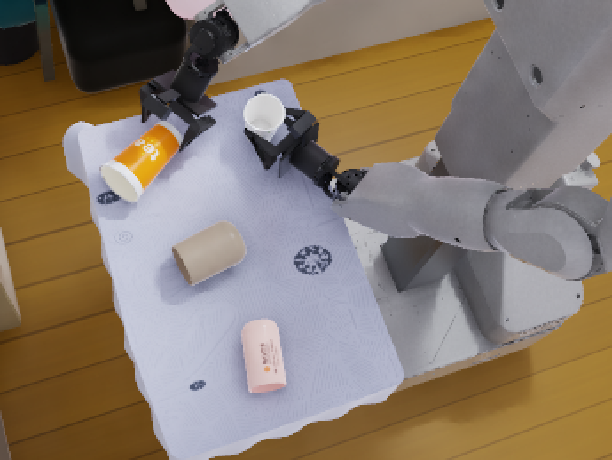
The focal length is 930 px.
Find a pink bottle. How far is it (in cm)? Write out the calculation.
Pixel: (268, 345)
Endpoints: (257, 320), (268, 390)
Size in pixels = √((268 - 257)² + (390 - 320)²) = 71 px
Real size ≈ 11.9 cm
Distance from the camera = focal length · real size / size in pixels = 930 · 11.9 / 71 = 155.9 cm
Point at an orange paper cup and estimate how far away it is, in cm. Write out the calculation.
Pixel: (141, 155)
Endpoints: (113, 190), (175, 128)
Size in pixels = √((175 - 113)² + (190 - 128)²) = 88 px
Real size ≈ 15.2 cm
Distance from the camera = focal length · real size / size in pixels = 930 · 15.2 / 88 = 160.6 cm
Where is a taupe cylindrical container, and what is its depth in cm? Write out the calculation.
Pixel: (219, 249)
Endpoints: (199, 231), (219, 271)
Size in pixels = √((219 - 199)² + (271 - 231)²) = 45 px
Real size ≈ 7.5 cm
Distance from the camera = focal length · real size / size in pixels = 930 · 7.5 / 45 = 155.0 cm
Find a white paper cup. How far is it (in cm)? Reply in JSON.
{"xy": [259, 109], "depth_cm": 167.4}
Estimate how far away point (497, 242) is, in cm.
129.4
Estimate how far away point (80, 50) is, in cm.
234.1
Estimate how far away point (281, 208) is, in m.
1.644
